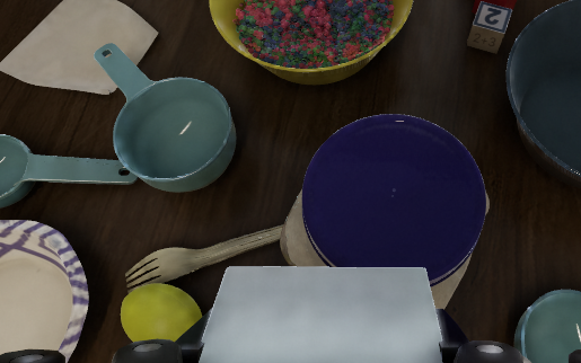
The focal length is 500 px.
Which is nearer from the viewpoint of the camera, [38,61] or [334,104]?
[334,104]

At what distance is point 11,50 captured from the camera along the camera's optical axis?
1.701 ft

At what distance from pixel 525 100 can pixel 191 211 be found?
1.003ft

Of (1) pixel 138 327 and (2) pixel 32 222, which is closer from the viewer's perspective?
(1) pixel 138 327

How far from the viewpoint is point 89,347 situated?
39.4 cm

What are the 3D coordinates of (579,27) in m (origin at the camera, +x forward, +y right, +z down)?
(0.397, 0.247, -0.132)

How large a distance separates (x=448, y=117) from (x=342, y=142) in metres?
0.205

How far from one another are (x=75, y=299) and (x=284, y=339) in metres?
0.307

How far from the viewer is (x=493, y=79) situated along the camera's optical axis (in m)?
0.435

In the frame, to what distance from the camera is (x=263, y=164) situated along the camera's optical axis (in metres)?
0.434

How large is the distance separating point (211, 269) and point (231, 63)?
0.197 metres

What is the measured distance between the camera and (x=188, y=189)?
1.313 feet

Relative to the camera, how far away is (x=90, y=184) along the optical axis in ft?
1.471

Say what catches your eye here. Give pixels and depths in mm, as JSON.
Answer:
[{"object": "small teal measuring cup", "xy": [5, 173], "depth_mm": 458}, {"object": "purple lid", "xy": [380, 160], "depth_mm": 253}, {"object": "large teal measuring cup", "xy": [188, 147], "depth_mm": 447}, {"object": "cream utensil", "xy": [169, 260], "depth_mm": 396}]

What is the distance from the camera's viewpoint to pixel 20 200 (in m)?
0.451

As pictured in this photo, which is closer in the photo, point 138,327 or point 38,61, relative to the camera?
point 138,327

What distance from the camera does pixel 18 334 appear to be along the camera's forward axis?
1.330 feet

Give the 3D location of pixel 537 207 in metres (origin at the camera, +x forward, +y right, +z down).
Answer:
(0.385, 0.201, 0.022)
